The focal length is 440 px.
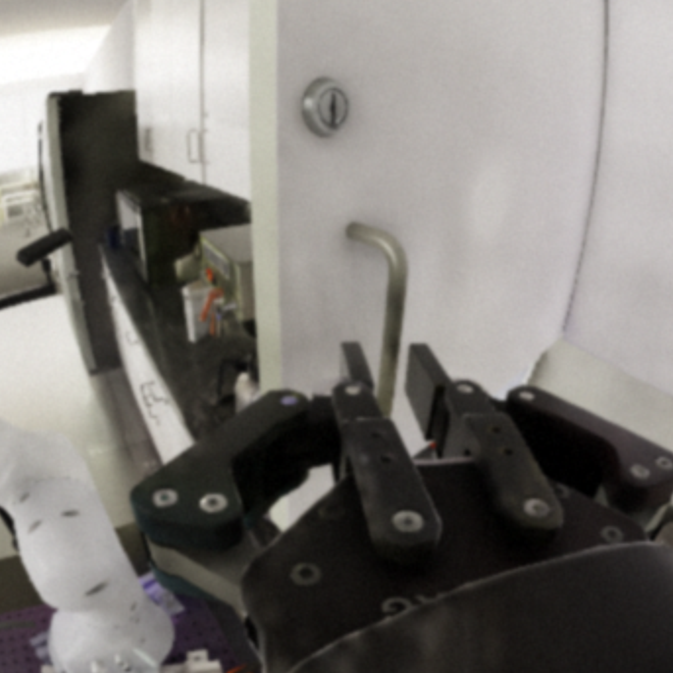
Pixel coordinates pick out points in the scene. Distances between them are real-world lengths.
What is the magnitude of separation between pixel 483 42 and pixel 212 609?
35.10 inches

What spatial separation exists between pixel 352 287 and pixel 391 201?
0.142 feet

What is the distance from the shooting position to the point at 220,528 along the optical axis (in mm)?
75

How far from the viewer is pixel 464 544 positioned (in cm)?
7.4

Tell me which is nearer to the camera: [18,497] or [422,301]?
[422,301]

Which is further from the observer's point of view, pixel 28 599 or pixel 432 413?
pixel 28 599

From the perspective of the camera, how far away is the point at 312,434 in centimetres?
12.0

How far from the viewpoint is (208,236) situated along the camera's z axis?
0.818 m

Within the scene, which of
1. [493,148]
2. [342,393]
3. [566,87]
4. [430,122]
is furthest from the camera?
[566,87]

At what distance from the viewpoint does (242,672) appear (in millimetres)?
566

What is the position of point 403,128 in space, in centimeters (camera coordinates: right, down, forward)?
(3.1, -9.2, 18.1)

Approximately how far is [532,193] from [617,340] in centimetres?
22.7

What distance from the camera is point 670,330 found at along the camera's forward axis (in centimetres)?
35.8

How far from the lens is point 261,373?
0.203 meters

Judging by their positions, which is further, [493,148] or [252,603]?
[493,148]

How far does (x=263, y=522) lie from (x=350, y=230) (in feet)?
2.348

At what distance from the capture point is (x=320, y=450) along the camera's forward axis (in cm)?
12.3

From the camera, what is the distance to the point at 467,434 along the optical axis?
0.341 feet

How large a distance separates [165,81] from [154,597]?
1757 millimetres

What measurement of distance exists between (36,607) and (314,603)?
0.918m

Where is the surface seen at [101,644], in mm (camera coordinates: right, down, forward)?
(-322, 445, 459)

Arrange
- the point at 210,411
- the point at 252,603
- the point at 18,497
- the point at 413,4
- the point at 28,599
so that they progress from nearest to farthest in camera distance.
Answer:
the point at 252,603 → the point at 413,4 → the point at 18,497 → the point at 28,599 → the point at 210,411

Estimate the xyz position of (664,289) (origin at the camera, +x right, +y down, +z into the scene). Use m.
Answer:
(0.325, -0.040, 0.354)
